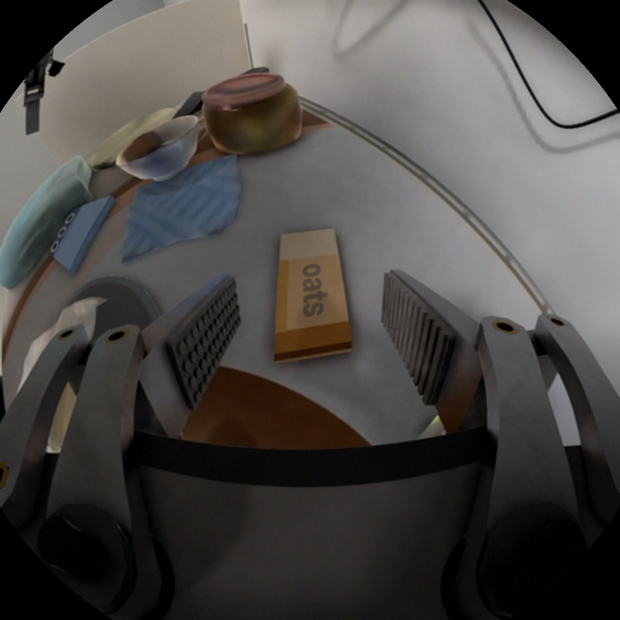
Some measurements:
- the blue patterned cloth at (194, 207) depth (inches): 8.4
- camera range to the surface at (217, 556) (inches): 0.5
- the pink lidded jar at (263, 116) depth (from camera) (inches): 8.0
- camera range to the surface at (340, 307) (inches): 6.4
